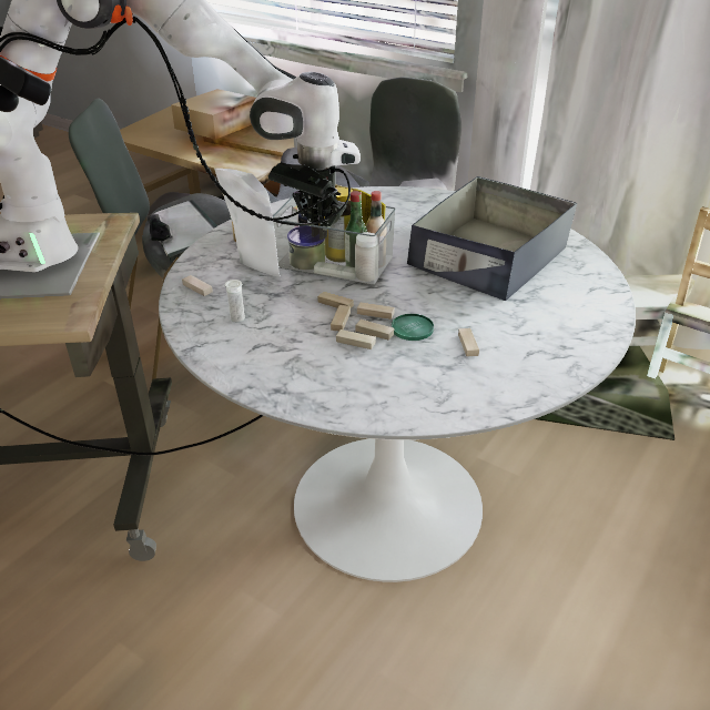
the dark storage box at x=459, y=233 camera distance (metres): 1.85
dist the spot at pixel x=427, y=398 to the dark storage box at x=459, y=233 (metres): 0.66
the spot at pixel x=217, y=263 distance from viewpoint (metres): 1.74
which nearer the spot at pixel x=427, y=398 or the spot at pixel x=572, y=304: spot at pixel x=427, y=398
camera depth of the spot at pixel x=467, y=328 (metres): 1.48
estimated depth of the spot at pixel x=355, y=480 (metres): 2.11
